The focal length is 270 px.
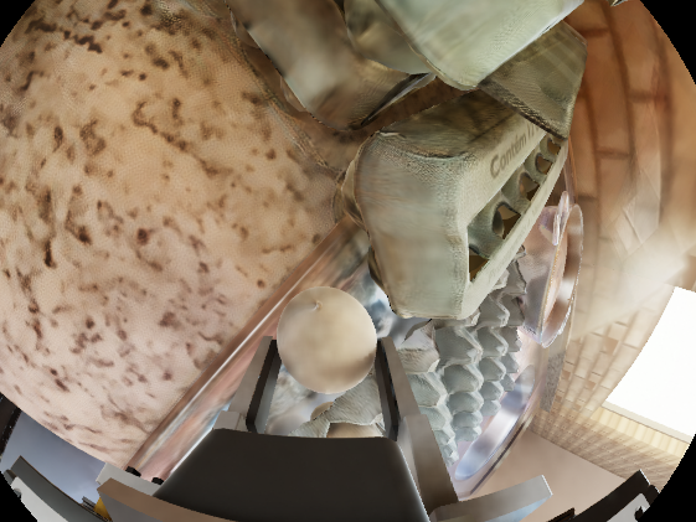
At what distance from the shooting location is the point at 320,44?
0.084 metres

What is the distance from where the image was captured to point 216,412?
13.3cm

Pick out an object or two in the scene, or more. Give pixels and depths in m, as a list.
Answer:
- egg carton [462, 211]: 0.095 m
- pale egg [319, 351]: 0.088 m

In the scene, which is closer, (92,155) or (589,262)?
(92,155)

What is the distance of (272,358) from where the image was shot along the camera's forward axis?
97 millimetres

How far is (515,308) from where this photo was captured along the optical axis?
26.1 centimetres

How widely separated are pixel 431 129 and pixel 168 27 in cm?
14.8

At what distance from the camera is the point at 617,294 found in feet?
1.125

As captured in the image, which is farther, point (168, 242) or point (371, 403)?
point (371, 403)

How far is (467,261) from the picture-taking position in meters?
0.110

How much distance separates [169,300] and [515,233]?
200mm

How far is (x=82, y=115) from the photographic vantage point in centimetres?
7.4

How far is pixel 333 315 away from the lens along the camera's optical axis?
90mm

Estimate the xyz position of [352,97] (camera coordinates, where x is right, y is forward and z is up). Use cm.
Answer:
(0.3, 9.9, 6.7)

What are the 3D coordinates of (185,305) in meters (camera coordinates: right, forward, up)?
(-0.086, 0.127, -0.024)

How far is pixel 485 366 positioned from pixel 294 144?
295mm

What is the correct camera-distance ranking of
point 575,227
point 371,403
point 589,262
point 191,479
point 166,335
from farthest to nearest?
point 589,262, point 575,227, point 371,403, point 166,335, point 191,479

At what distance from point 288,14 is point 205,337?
0.541 ft
